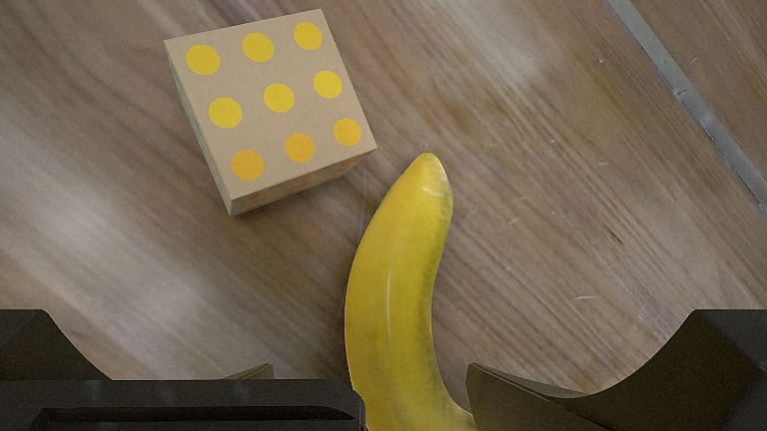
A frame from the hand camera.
For pointing at the patterned cube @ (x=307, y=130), the required shift in the wrist image is up.
For pointing at point (x=303, y=176), the required shift in the wrist image is up.
For pointing at point (x=312, y=211), the required shift in the wrist image is up.
The patterned cube lies ahead of the gripper tips, along the gripper axis, by 3 centimetres.
The approach depth from the fingertips to point (x=360, y=336) is about 2 centimetres.
The end effector reaches the toy banana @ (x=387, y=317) with its fingertips after moving 1 centimetre right, 1 centimetre up and 2 centimetres forward.
The left/right gap between the gripper fingers and point (x=303, y=176) measures 2 centimetres left.
